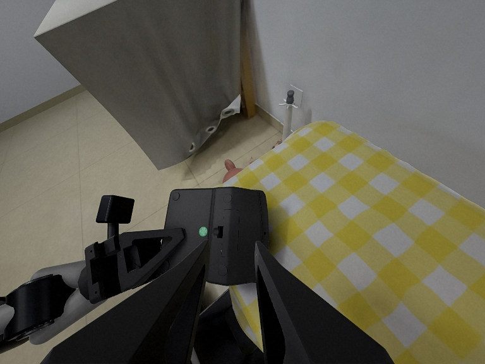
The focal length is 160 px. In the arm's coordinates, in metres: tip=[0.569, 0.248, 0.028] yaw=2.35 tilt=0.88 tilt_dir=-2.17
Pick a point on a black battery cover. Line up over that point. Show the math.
Black battery cover: pixel (228, 251)
Where the gripper would land: (253, 258)
Gap right in the picture ≈ -0.025 m
Gap up in the picture ≈ 0.005 m
Picture right, in the arm's axes = (cos(yaw), sin(yaw)) = (cos(2.35), sin(2.35)) = (-0.703, 0.711)
Picture up, in the arm's axes = (-sin(yaw), cos(yaw)) = (-0.711, -0.703)
Move = gap right × picture right + gap up × picture up = -0.025 × (-0.703, 0.711) + 0.005 × (-0.711, -0.703) = (0.014, -0.021) m
Goal = tip + move = (0.569, 0.248) + (0.014, -0.021) = (0.583, 0.227) m
Distance to move = √(0.014² + (-0.021)²) = 0.025 m
Lined up before the move (within 0.02 m)? 0.025 ≥ 0.02, so no
